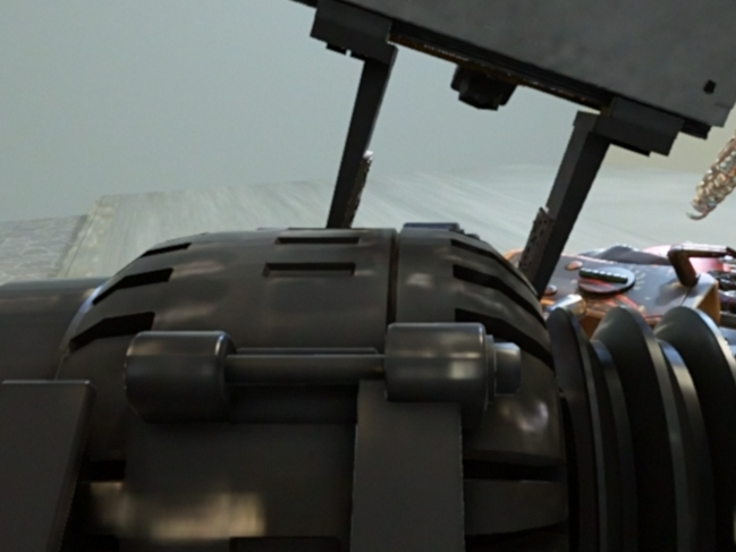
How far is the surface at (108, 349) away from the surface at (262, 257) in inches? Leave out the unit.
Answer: 1.4
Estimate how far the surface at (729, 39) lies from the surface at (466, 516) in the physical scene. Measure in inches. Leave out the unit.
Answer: 7.1
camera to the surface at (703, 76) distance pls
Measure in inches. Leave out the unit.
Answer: 9.5
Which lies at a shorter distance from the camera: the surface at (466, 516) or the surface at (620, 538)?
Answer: surface at (466, 516)
